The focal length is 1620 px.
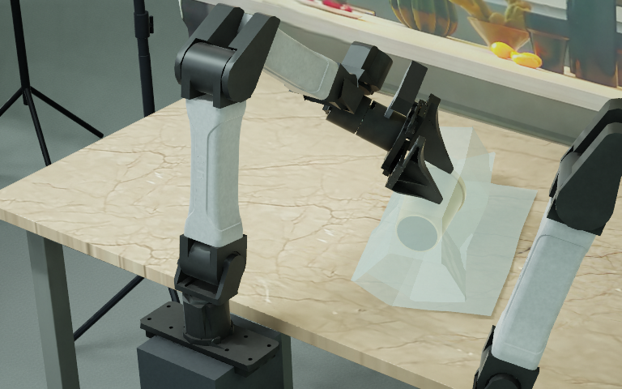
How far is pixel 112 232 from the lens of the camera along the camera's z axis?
8.182 ft

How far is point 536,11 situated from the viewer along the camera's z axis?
258.4 centimetres

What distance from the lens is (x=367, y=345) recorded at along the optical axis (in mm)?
2184

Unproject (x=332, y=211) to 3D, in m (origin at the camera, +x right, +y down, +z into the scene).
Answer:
(0.033, 0.027, 2.526)

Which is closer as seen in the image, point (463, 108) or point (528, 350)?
point (528, 350)

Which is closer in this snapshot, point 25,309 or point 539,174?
point 539,174

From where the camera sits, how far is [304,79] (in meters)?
2.194

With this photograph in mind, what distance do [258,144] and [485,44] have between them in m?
0.417

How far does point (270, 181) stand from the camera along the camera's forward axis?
262.7cm

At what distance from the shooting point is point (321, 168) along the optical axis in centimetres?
266.2

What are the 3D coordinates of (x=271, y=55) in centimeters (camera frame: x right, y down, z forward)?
(-5.1, -18.1, 211.6)

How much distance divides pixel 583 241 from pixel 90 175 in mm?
1114

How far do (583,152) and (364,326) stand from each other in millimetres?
550

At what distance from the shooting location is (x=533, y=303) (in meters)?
1.834

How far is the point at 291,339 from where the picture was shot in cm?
357.4

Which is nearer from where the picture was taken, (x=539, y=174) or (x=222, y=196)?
(x=222, y=196)

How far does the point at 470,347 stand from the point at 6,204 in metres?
0.836
